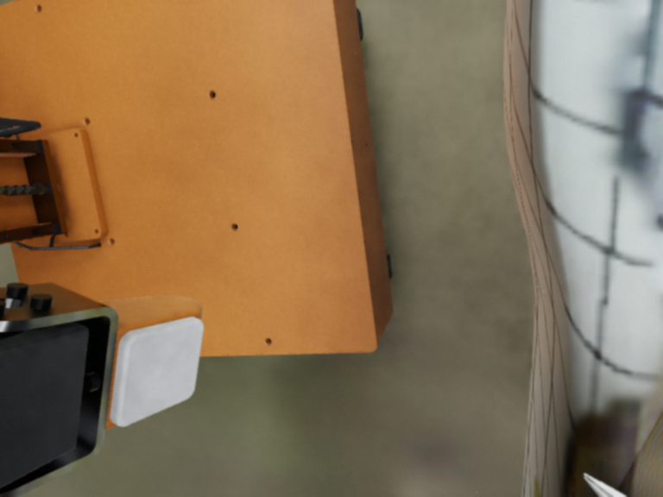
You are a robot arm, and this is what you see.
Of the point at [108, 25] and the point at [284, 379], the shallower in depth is the point at [108, 25].
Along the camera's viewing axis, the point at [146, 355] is 105 millimetres out.
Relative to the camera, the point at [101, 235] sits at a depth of 715 millimetres.
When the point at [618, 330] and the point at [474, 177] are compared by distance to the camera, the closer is the point at [618, 330].
